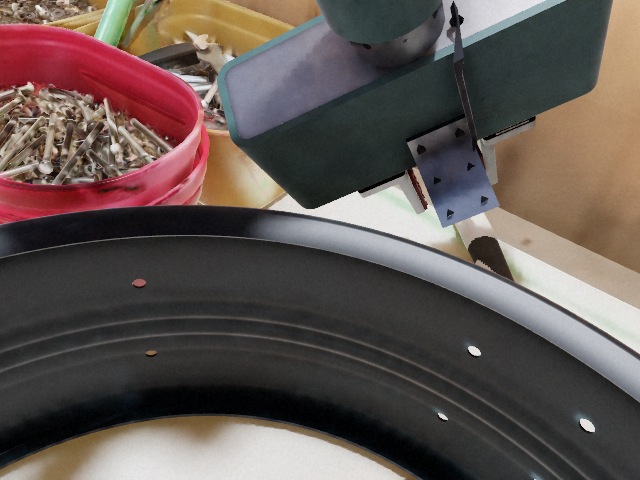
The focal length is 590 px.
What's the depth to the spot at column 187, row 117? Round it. about 35 cm
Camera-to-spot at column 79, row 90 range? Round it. about 40 cm
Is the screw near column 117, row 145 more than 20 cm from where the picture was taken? yep
